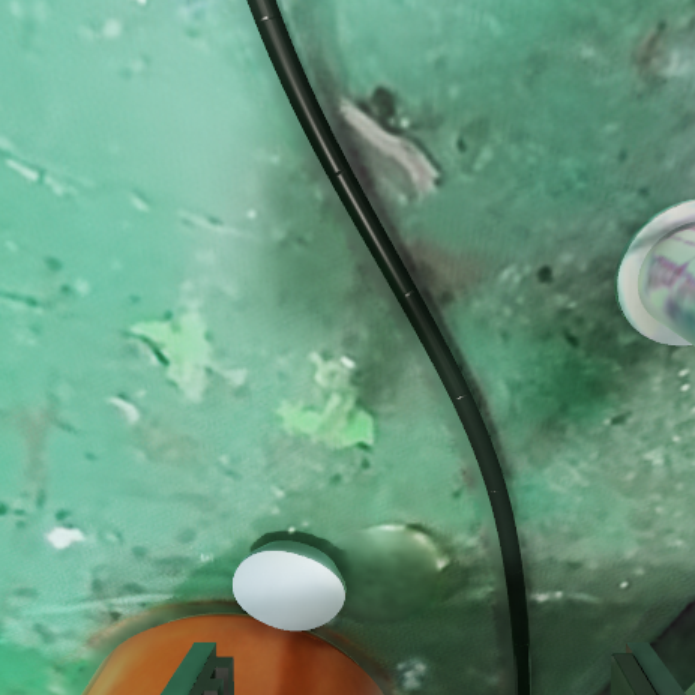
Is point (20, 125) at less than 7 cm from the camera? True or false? false
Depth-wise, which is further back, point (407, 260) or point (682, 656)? point (682, 656)
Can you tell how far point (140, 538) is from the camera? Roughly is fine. 19 cm
